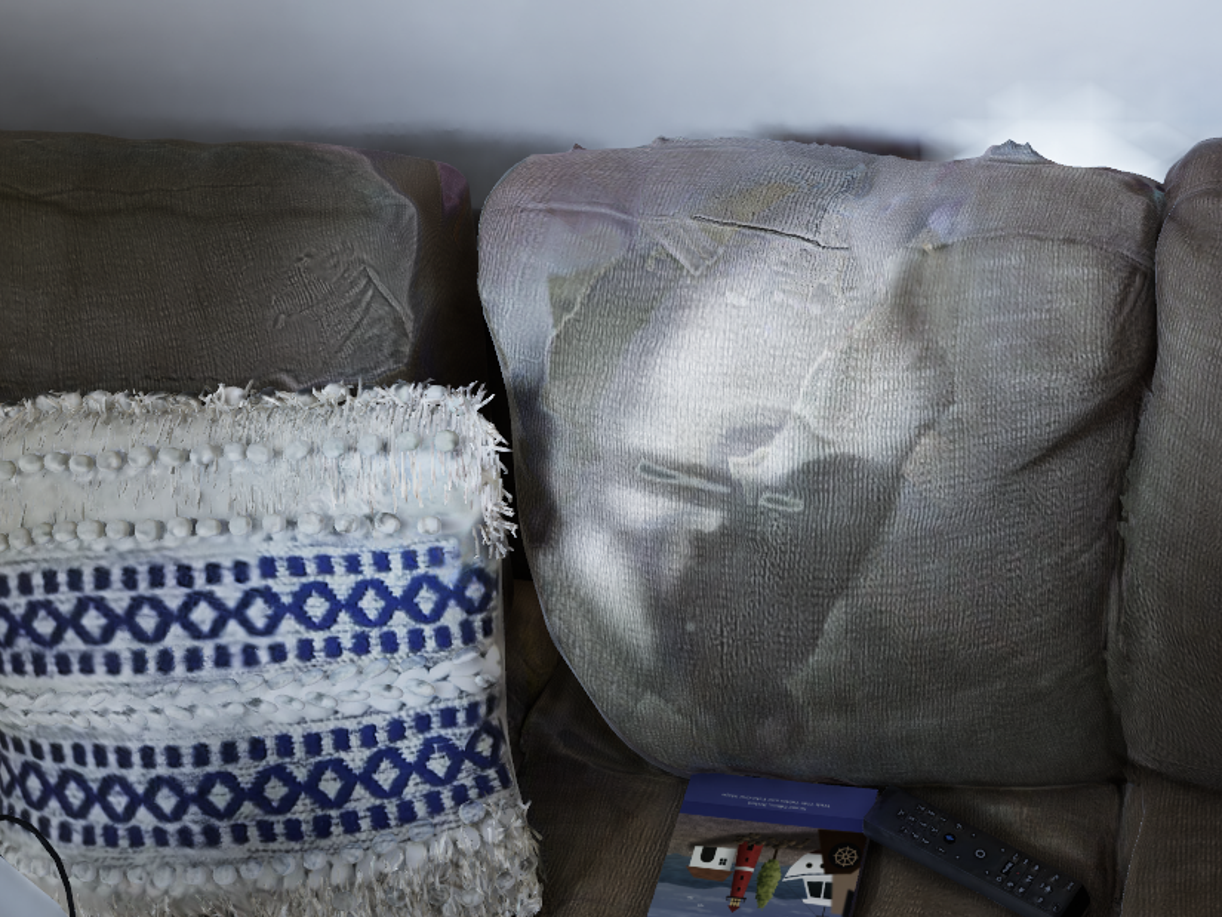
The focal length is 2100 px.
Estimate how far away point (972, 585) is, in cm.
158.2
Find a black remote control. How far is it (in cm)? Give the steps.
Pixel: (898, 827)
Edge pixels: (872, 807), (1082, 913)
Span in pixels = √((1082 − 872)² + (913 − 807)²) = 235 px
Physical span ≈ 18.1 cm
Depth = focal length × physical span ÷ span in pixels = 2100 × 18.1 ÷ 235 = 161.7 cm
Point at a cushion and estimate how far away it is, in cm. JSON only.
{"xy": [759, 442], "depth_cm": 156.4}
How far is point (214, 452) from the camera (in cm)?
158.6
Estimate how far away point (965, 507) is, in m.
1.560
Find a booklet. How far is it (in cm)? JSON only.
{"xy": [720, 911], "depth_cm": 161.6}
